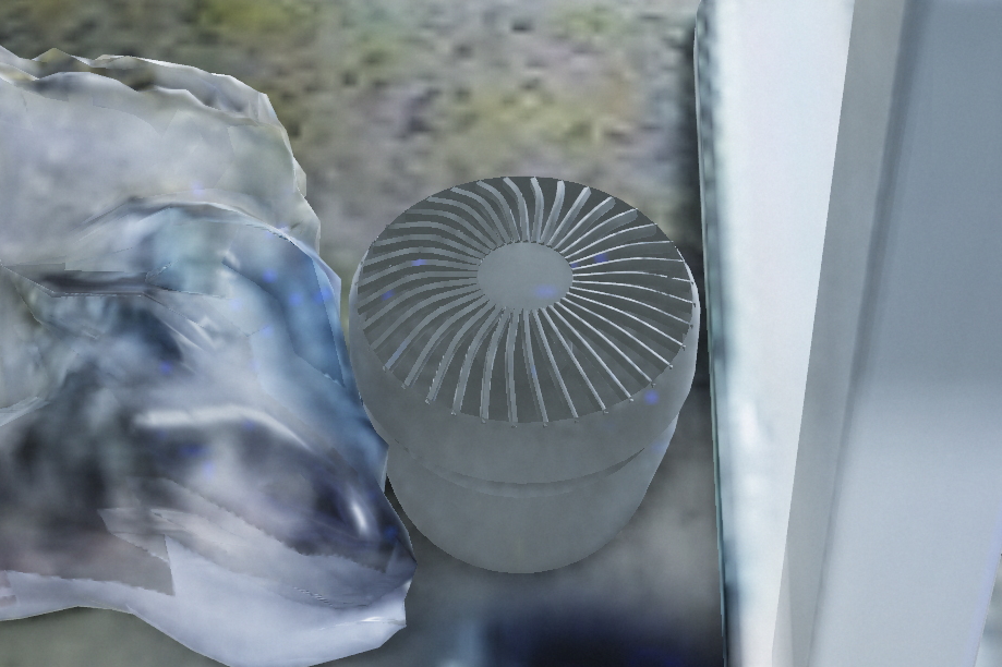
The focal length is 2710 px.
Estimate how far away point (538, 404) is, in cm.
83.2
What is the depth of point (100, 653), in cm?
88.7
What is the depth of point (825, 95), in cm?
100.5
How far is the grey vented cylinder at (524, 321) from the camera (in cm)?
94.4
